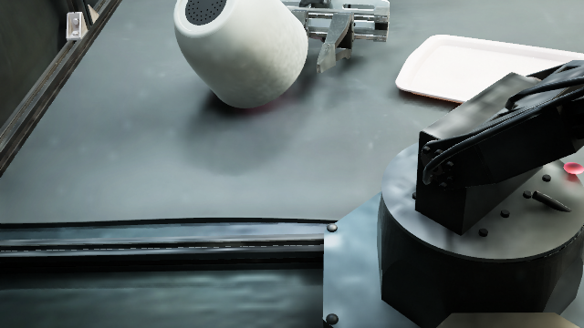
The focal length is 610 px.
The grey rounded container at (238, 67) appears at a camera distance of 60cm.
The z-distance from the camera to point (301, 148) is 60cm.
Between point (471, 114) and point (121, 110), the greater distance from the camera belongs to point (121, 110).
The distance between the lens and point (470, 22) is 81cm.
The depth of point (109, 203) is 55cm.
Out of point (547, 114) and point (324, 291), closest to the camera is point (547, 114).
